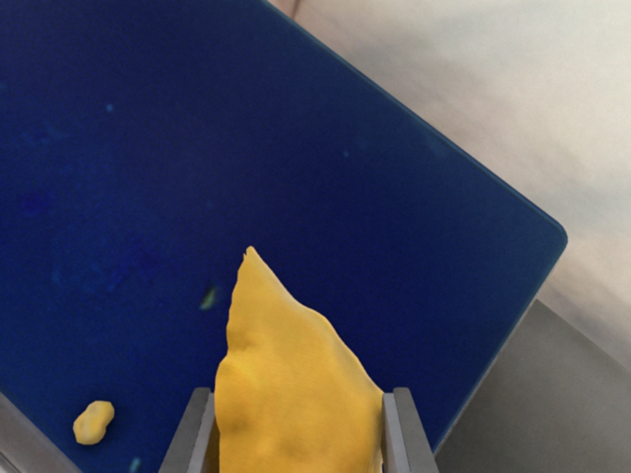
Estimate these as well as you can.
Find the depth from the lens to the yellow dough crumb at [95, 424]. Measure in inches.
7.8 in or so.
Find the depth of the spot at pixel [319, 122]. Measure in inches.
11.1 in or so.
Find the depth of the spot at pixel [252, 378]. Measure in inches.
5.5 in or so.
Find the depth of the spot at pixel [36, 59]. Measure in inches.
10.4 in or so.
